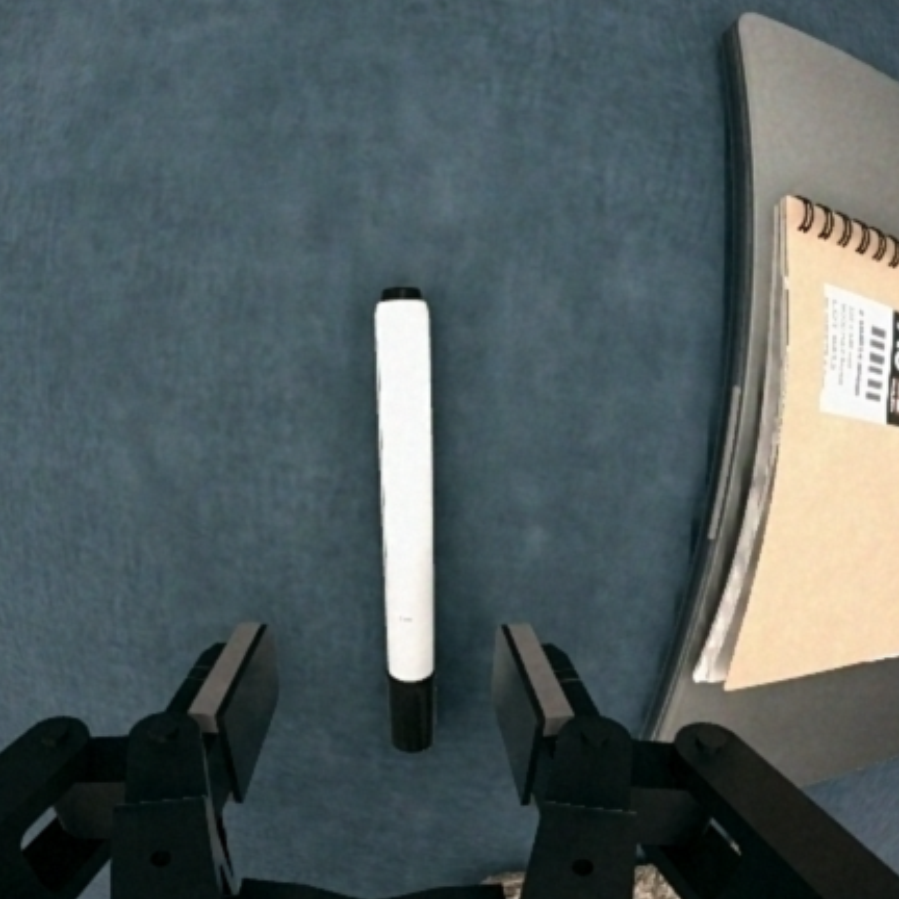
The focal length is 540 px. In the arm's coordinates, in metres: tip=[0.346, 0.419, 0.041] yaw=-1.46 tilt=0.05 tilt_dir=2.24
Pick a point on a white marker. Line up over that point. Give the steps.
White marker: pixel (417, 515)
Where the gripper would land: (392, 592)
Gap right in the image ≈ 0.007 m
Gap up in the image ≈ 0.024 m
Image right, in the arm's axes = (cos(yaw), sin(yaw)) = (cos(-1.46), sin(-1.46)) = (0.111, -0.994)
Image up, in the arm's axes = (-sin(yaw), cos(yaw)) = (0.994, 0.111)
Move = gap right · image right + gap up · image up = 0.007 · (0.111, -0.994) + 0.024 · (0.994, 0.111) = (0.025, -0.004) m
Goal = tip + move = (0.346, 0.419) + (0.025, -0.004) = (0.371, 0.415) m
Distance to move = √(0.025² + (-0.004)²) = 0.025 m
Lined up to begin with (within 0.02 m)? 0.025 ≥ 0.02, so no
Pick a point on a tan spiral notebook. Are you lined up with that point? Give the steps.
Tan spiral notebook: pixel (820, 579)
Where the gripper would land: (392, 592)
Gap right in the image ≈ 0.135 m
Gap up in the image ≈ 0.006 m
Image right, in the arm's axes = (cos(yaw), sin(yaw)) = (cos(-1.46), sin(-1.46)) = (0.111, -0.994)
Image up, in the arm's axes = (-sin(yaw), cos(yaw)) = (0.994, 0.111)
Move = gap right · image right + gap up · image up = 0.135 · (0.111, -0.994) + 0.006 · (0.994, 0.111) = (0.021, -0.134) m
Goal = tip + move = (0.346, 0.419) + (0.021, -0.134) = (0.367, 0.285) m
Distance to move = √(0.021² + (-0.134)²) = 0.136 m
Lined up (within 0.02 m)? 0.136 ≥ 0.02, so no
